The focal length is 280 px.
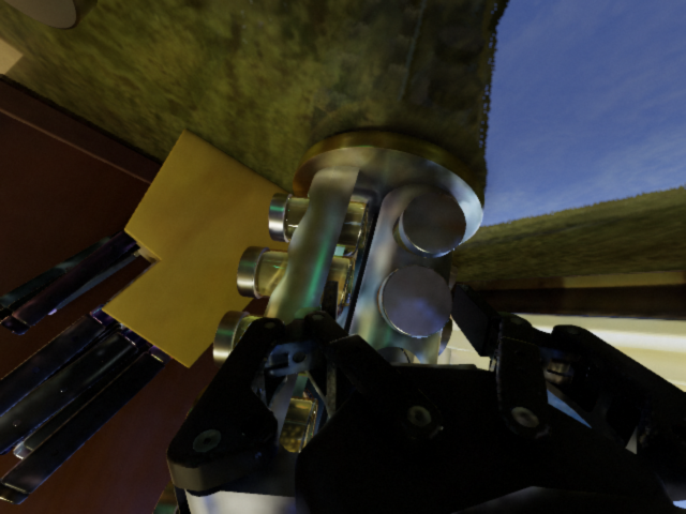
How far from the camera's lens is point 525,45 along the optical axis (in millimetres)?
146

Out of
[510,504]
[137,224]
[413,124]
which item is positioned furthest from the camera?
[137,224]

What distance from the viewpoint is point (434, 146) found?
0.684ft

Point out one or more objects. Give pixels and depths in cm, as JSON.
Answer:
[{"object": "knife", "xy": [27, 411], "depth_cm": 20.1}, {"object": "jar", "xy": [266, 274], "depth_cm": 21.5}]

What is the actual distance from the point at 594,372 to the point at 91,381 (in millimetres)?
321

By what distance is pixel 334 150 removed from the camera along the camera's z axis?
0.219 m

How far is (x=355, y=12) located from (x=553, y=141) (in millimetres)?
154

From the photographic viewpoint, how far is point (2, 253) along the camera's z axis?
0.272 metres

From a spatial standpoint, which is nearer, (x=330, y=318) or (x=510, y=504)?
(x=510, y=504)

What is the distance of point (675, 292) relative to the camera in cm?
28.6

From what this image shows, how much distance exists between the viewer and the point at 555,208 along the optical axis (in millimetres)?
252

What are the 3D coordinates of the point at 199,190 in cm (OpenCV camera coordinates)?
(-14.4, -6.7, 28.1)

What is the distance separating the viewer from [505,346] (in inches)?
3.68

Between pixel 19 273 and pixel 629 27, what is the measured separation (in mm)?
494

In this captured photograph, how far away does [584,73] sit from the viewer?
0.151 metres

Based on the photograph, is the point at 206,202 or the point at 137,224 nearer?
the point at 137,224

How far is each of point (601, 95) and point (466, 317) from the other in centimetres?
14.9

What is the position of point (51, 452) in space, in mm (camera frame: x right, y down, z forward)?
(-213, 143, 204)
